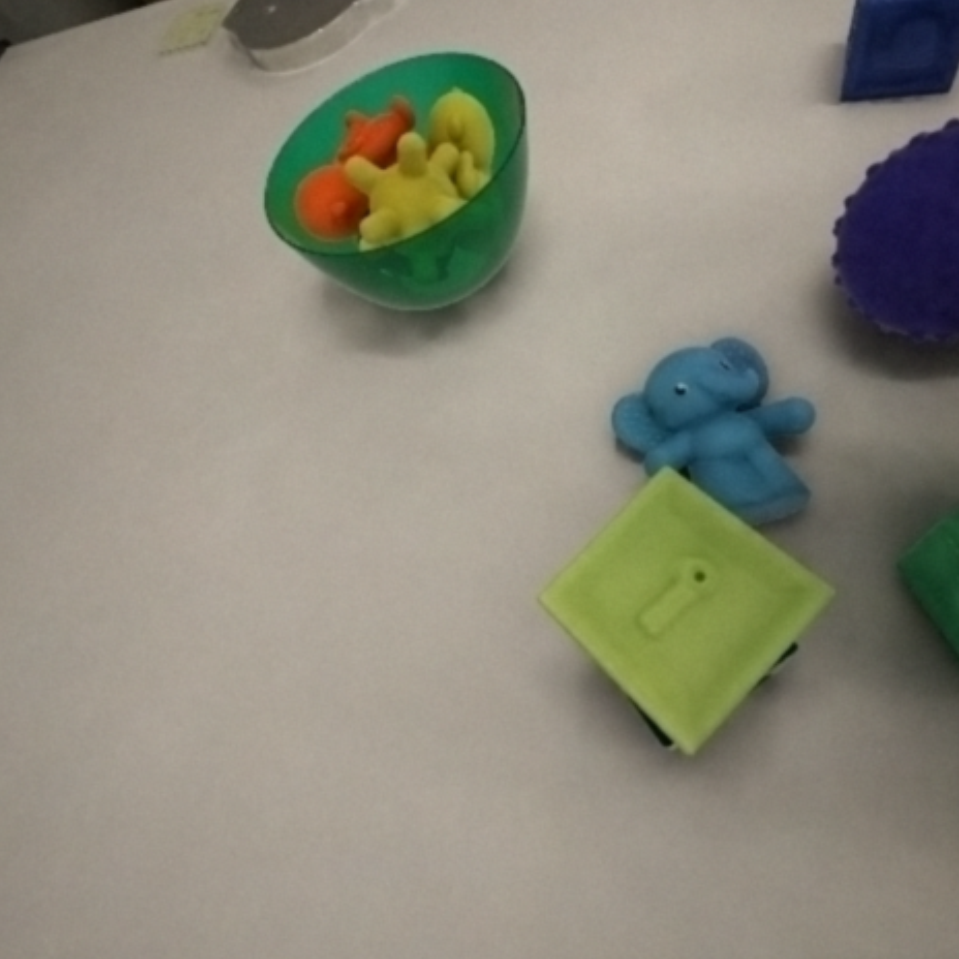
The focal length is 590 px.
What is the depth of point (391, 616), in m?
0.290
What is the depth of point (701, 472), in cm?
25.4
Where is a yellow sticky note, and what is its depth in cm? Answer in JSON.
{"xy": [199, 19], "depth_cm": 65.3}
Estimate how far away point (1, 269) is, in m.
0.546
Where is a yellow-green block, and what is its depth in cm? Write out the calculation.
Position in the image: (666, 610)
Edge pixels: (604, 527), (763, 675)
Span in the image = √((763 - 604)² + (675 - 527)²) = 217 px
Actual span ≈ 5.3 cm
Distance = focal length · actual span / span in the image = 590 · 5.3 / 217 = 14.4 cm
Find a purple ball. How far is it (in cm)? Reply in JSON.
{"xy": [943, 209], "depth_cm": 21.2}
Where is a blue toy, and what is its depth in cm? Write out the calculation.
Position in the image: (701, 379)
Edge pixels: (653, 366), (800, 508)
Span in the image = √((800 - 653)² + (508 - 366)²) = 204 px
Actual span ≈ 8.8 cm
Distance = focal length · actual span / span in the image = 590 · 8.8 / 204 = 25.5 cm
